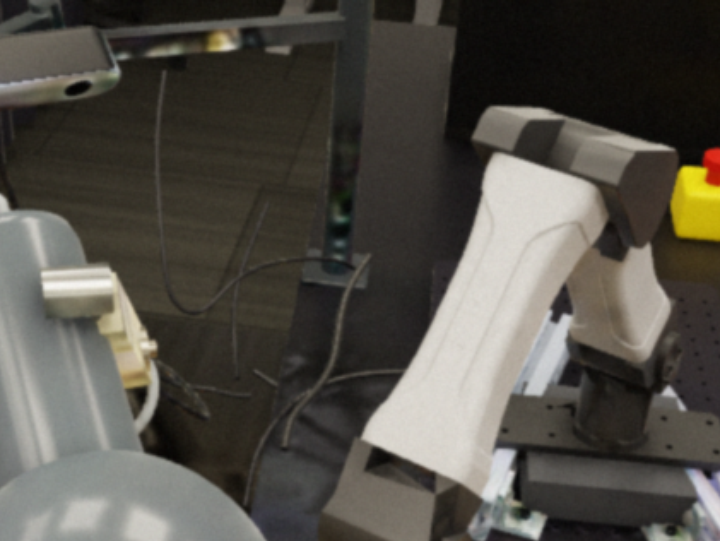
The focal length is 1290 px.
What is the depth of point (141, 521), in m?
0.438
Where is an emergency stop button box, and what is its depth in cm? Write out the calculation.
Position in the image: (714, 202)
Opposite edges: (710, 149), (710, 239)
Size in pixels = 239 - 149 = 90 px
Physical size ~ 10.2 cm
Depth = focal length * physical size / size in pixels = 1290 * 10.2 / 90 = 146.2 cm
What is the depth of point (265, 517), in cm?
108.4
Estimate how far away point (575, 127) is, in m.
0.778
